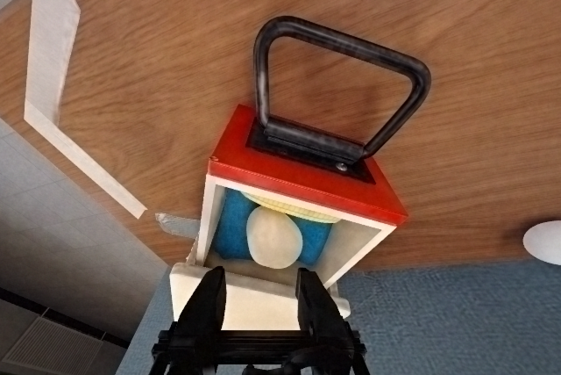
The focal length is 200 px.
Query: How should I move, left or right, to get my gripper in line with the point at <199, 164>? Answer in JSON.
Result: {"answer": "left"}
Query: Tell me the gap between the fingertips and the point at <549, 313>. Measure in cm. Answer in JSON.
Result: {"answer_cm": 33.4}
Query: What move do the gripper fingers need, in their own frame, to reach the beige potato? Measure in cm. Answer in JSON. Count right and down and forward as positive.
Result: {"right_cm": 0.8, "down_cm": -3.0, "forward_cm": 1.6}
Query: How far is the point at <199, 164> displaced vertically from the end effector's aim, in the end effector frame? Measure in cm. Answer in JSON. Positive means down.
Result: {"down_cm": -5.8}
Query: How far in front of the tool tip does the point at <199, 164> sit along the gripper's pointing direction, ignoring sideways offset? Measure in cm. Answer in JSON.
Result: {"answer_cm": 9.6}
